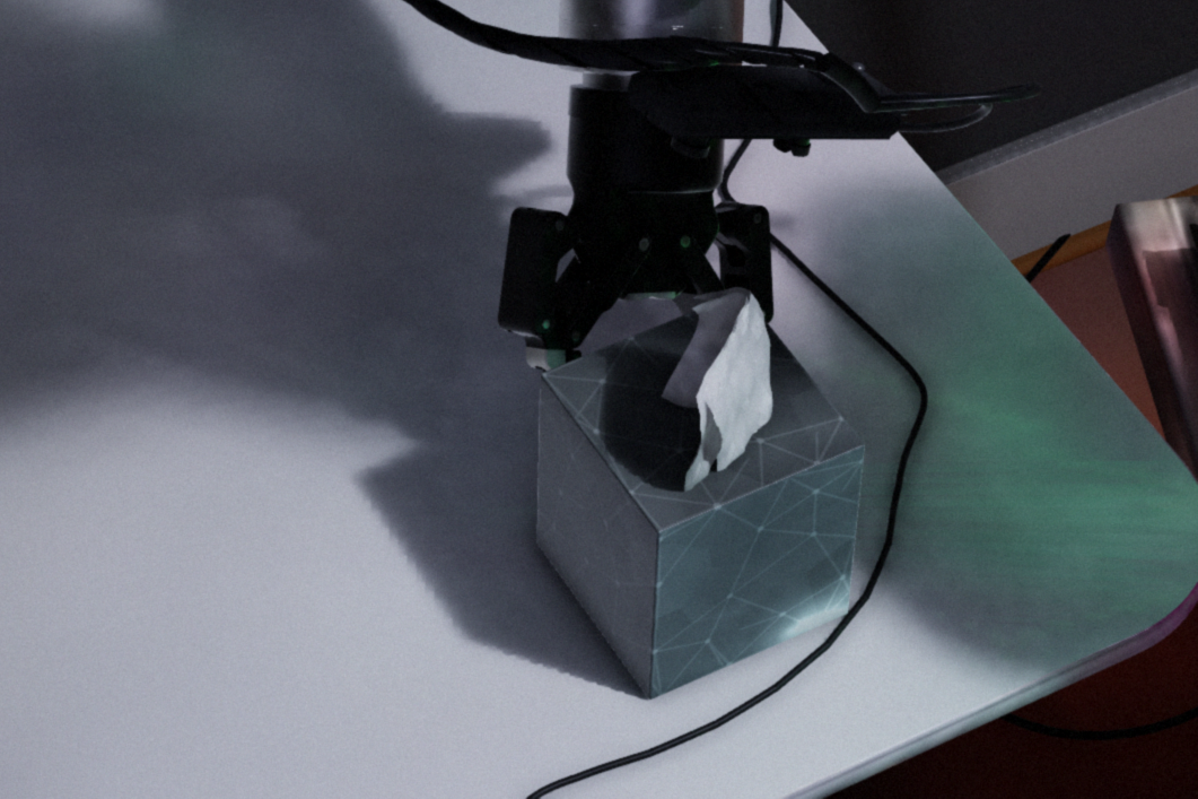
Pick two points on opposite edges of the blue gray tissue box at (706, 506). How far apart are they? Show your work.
Actual span: about 16.4 cm
Edges: (632, 336), (768, 648)
Span in pixels = sqrt((768 - 632)^2 + (648 - 336)^2) = 340 px
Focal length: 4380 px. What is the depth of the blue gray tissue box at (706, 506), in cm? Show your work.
Distance = focal length * actual span / span in pixels = 4380 * 16.4 / 340 = 211.3 cm
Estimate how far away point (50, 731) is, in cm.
205.0
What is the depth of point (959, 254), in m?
2.26
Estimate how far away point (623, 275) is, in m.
2.09
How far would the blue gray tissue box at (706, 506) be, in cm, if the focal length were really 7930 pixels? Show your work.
Distance = focal length * actual span / span in pixels = 7930 * 16.4 / 340 = 382.5 cm
